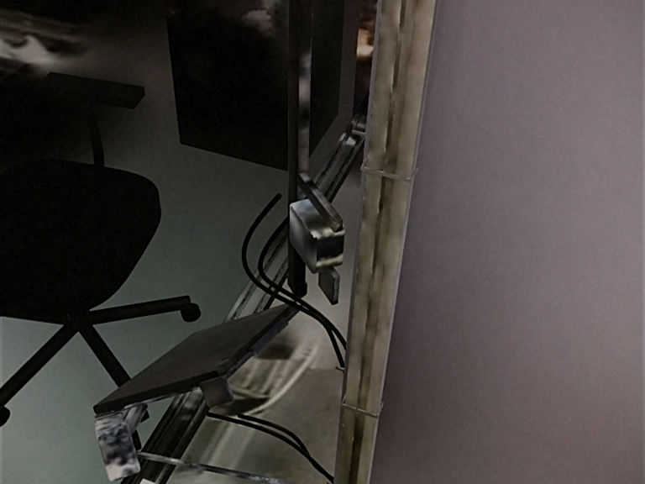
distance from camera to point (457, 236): 51.6 cm.
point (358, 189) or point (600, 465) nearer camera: Point (600, 465).
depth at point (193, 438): 111.9 cm.
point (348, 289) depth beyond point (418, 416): 69.5 cm.
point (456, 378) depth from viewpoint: 60.9 cm.
